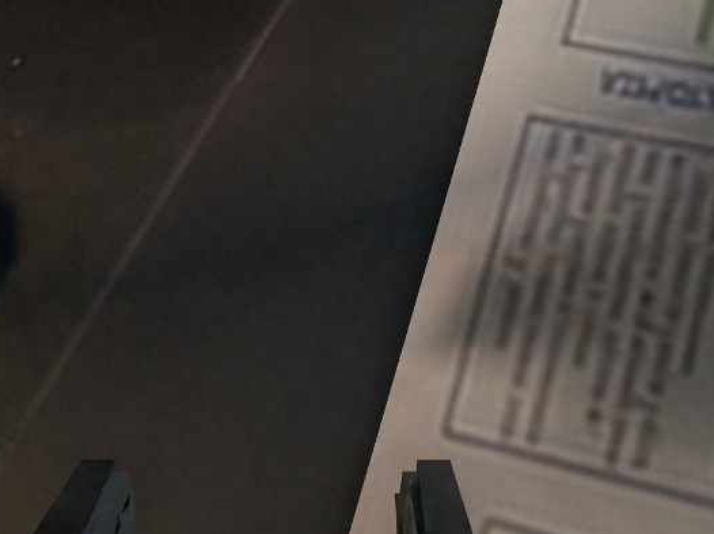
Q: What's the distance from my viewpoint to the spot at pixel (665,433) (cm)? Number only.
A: 14.8
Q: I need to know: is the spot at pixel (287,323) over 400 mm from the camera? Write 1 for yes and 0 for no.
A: 0
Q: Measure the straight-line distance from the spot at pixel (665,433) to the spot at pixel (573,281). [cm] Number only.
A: 3.3
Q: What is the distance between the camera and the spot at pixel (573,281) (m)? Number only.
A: 0.159
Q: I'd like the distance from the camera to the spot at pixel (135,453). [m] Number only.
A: 0.168
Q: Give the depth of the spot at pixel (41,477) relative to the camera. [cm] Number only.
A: 17.0
